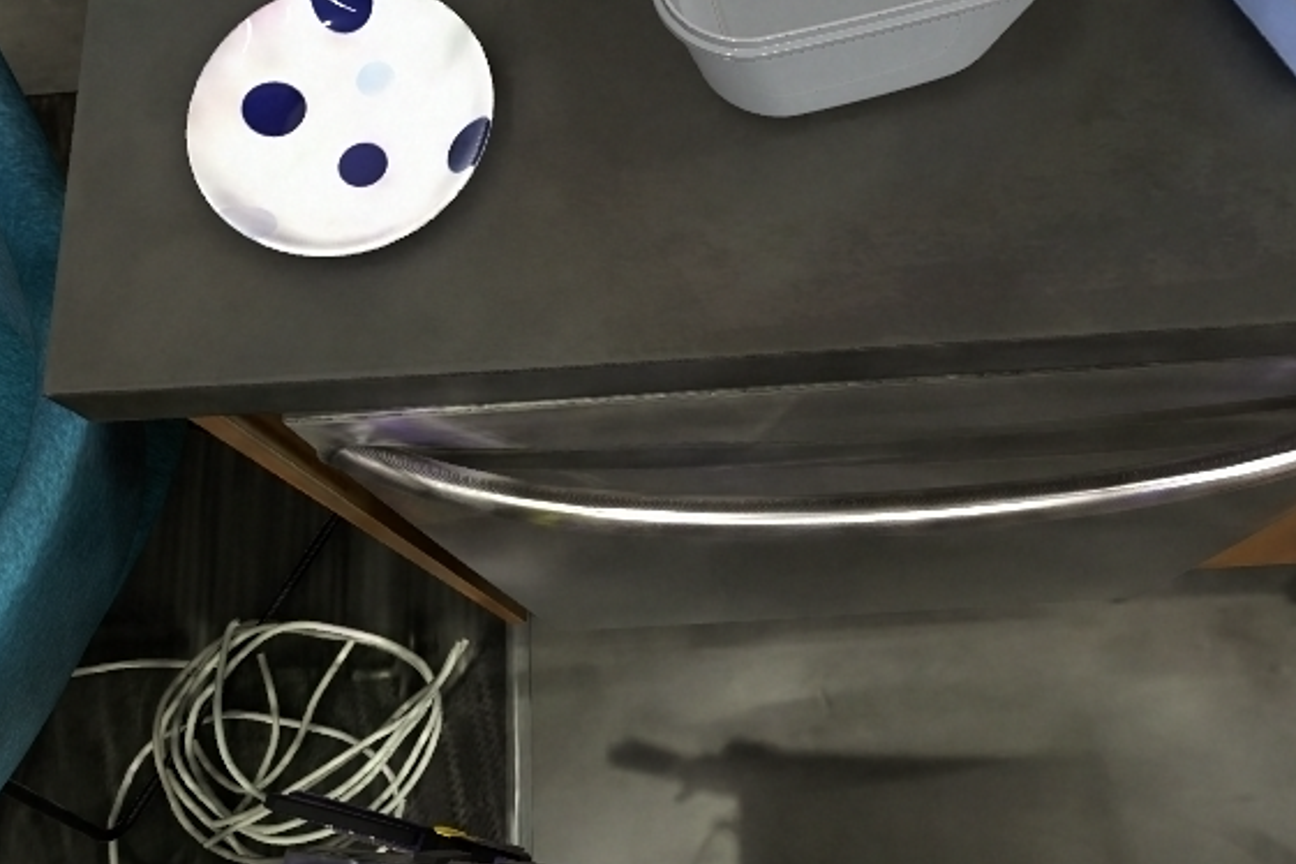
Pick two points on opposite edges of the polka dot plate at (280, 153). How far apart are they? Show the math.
Real span ≈ 13.9 cm
Edge pixels: (187, 117), (492, 117)
Apparent span = 492 - 187 = 305 px
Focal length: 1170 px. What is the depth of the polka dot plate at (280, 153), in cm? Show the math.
Distance from the camera = focal length * real span / apparent span = 1170 * 13.9 / 305 = 53.3 cm
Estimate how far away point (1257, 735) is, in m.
1.261
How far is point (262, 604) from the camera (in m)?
1.374
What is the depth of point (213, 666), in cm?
134.1
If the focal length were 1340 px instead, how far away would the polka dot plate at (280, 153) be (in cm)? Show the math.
Distance from the camera = focal length * real span / apparent span = 1340 * 13.9 / 305 = 61.1 cm
